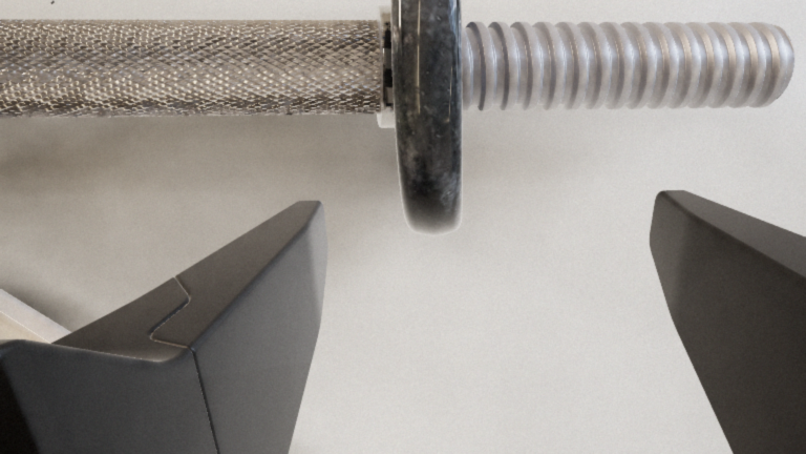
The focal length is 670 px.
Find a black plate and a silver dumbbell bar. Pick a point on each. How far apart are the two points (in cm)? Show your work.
Black plate: pixel (439, 184), depth ≈ 15.5 cm
Silver dumbbell bar: pixel (253, 71), depth ≈ 17.0 cm
Offset across the image ≈ 5.5 cm
Depth offset = 17.0 - 15.5 = 1.5 cm
Total distance = √(offset across the image² + depth offset²) = √(5.5² + 1.5²) = 5.7 cm
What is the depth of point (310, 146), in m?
0.228
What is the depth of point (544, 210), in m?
0.235
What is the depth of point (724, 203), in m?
0.242
